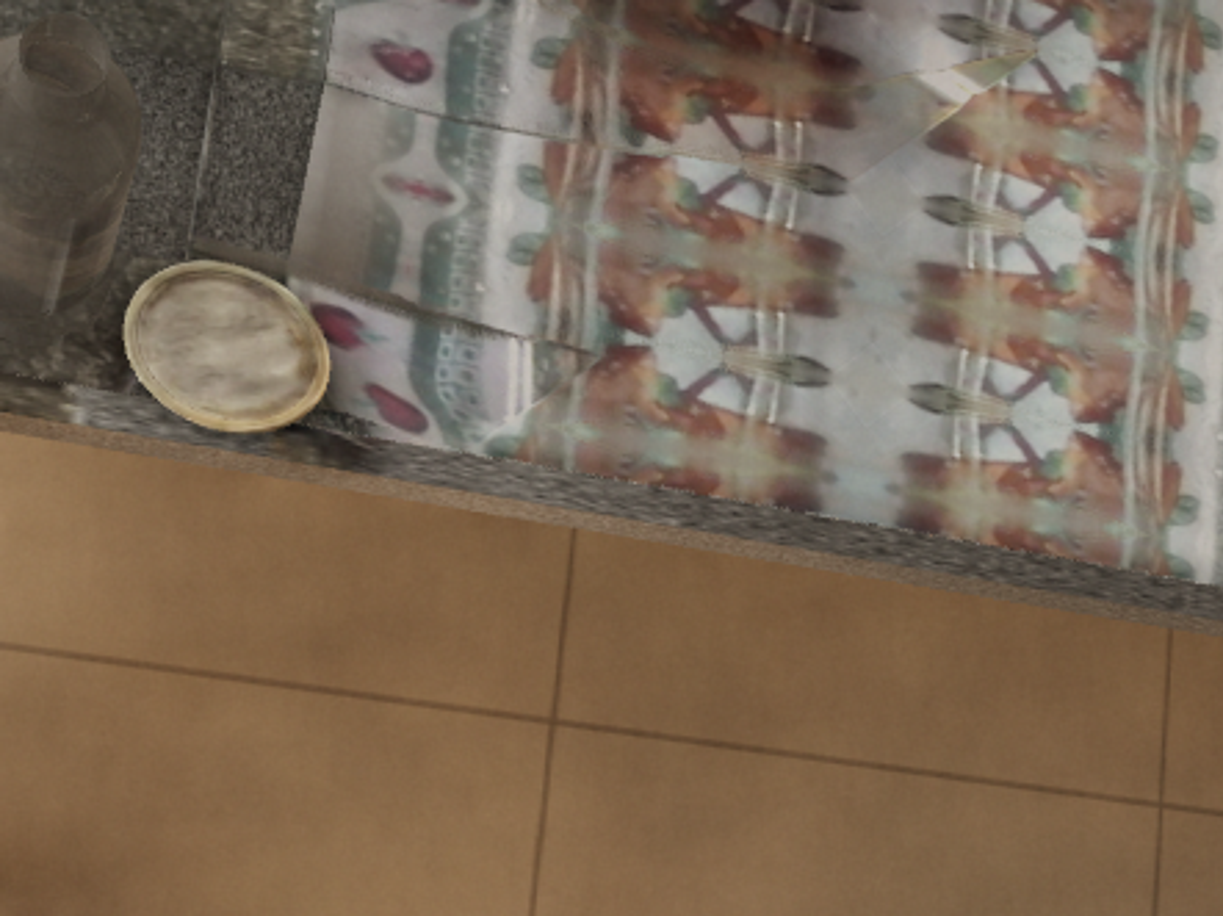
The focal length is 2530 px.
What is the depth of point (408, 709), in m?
2.162
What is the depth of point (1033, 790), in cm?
236.2
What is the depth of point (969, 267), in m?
1.492
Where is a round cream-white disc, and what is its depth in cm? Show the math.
Position in the image: (214, 319)
Endpoints: (127, 314), (328, 381)
Size in the image = √((328 − 127)² + (381 − 314)²) = 212 px
Physical size ≈ 10.4 cm
Depth = focal length × physical size / size in the image = 2530 × 10.4 / 212 = 124.1 cm
